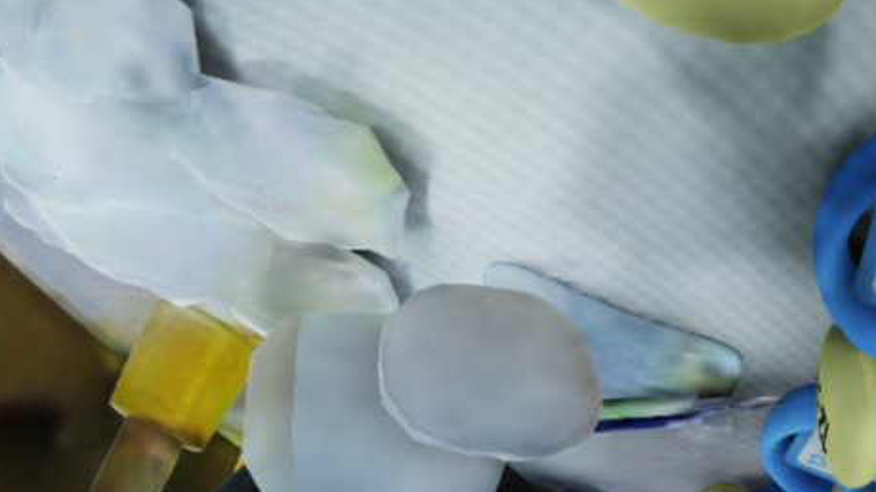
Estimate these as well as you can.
Q: Measure the gap from the fingertips to the yellow tapered cylinder at (178, 382).
A. 0.342 m
B. 1.106 m
C. 0.190 m
D. 0.615 m
A: C.
Q: Estimate how far from the lens the white crumpled scraps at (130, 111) is.
A. 0.091 m
B. 0.143 m
C. 0.058 m
A: B.
Q: What left-right and up-down translation of the end effector aligns it with the white crumpled scraps, leaving depth alone?
A. 0.064 m right; 0.063 m down
B. 0.064 m left; 0.063 m up
C. 0.064 m right; 0.063 m up
D. 0.064 m left; 0.063 m down
A: B.
